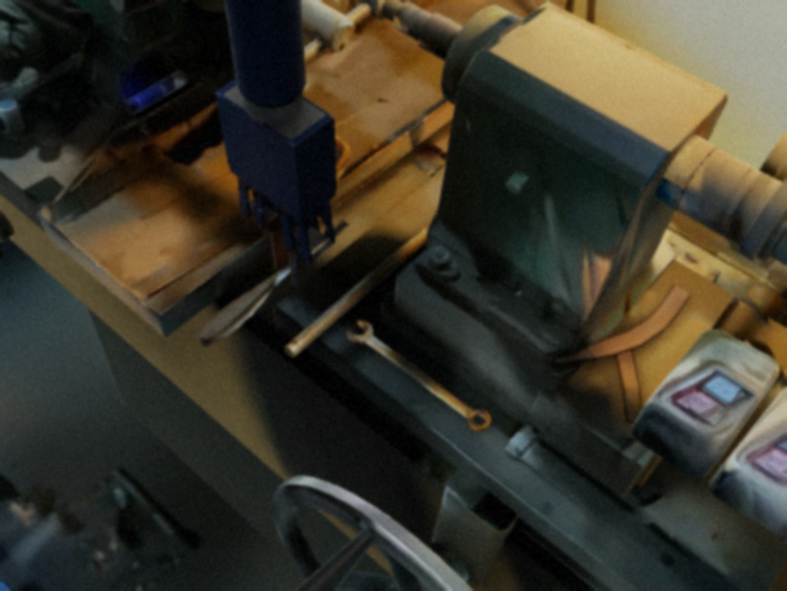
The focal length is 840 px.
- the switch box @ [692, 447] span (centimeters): 10
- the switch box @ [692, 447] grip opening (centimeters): 6
